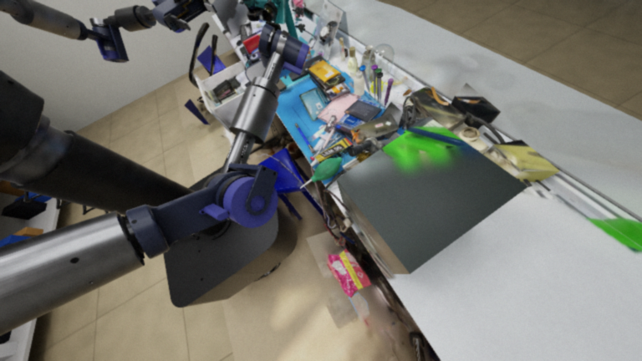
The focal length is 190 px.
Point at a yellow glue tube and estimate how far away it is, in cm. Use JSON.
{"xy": [346, 142], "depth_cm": 59.9}
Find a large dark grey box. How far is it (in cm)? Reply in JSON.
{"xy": [456, 185], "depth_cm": 31.0}
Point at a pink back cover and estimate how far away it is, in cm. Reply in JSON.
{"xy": [333, 109], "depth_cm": 67.3}
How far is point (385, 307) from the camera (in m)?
0.988
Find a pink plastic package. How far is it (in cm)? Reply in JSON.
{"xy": [359, 281], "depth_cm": 80.0}
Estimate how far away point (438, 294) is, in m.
0.396
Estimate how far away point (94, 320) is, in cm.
126.5
